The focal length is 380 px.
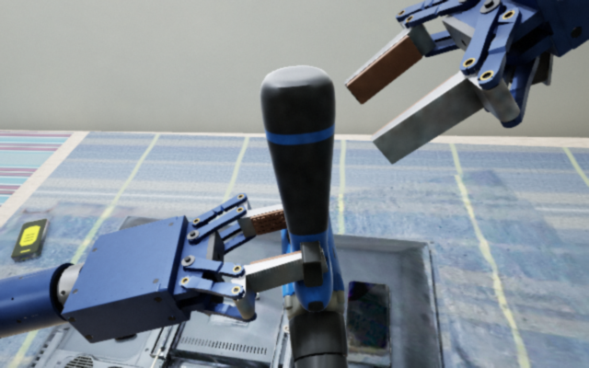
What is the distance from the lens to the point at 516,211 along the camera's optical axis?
937 millimetres

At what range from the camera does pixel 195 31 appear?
1.062 m

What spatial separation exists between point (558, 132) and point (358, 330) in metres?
0.921

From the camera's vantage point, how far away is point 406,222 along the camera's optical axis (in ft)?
3.058

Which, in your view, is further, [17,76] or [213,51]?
[17,76]

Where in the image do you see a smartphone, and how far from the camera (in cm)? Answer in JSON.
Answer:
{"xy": [373, 344], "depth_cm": 65.5}

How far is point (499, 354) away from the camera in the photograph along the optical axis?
68.7 cm

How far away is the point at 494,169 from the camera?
3.458ft

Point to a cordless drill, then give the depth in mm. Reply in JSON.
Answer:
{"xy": [308, 123], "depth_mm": 219}

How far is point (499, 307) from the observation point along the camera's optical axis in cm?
75.3

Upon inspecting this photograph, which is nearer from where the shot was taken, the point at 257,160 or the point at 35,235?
the point at 35,235

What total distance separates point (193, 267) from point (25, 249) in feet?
2.808

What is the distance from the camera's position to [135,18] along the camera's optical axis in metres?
1.057

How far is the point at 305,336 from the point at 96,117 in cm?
126.6

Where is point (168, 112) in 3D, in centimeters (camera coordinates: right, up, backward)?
(-41.1, 23.3, -125.4)

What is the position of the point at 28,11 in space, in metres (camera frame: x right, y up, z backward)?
(-0.745, 0.484, -1.076)

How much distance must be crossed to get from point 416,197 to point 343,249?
29.1 cm

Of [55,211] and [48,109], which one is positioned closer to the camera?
[55,211]

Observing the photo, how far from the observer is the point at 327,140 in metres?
0.232
